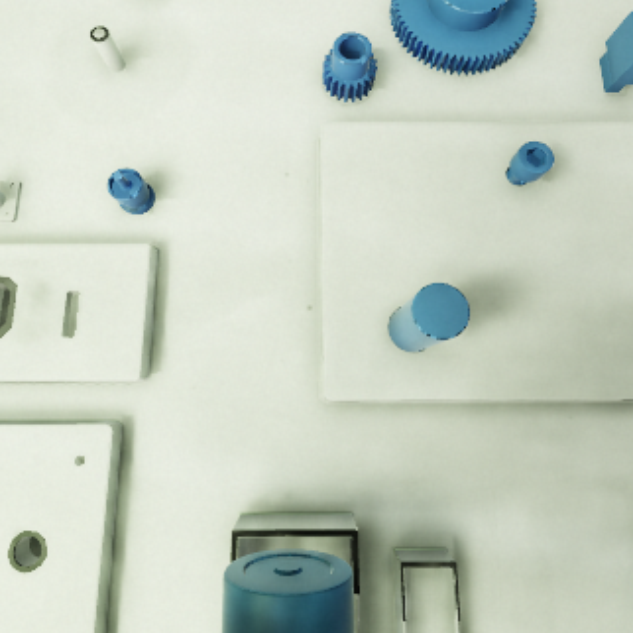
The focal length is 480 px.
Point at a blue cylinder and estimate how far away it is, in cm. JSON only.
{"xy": [447, 311], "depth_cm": 13.5}
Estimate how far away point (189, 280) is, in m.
0.188
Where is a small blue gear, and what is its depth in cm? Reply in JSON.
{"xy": [348, 63], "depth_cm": 18.9}
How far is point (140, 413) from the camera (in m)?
0.176
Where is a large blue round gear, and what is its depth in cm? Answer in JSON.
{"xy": [474, 18], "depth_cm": 19.8}
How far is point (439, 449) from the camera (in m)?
0.173
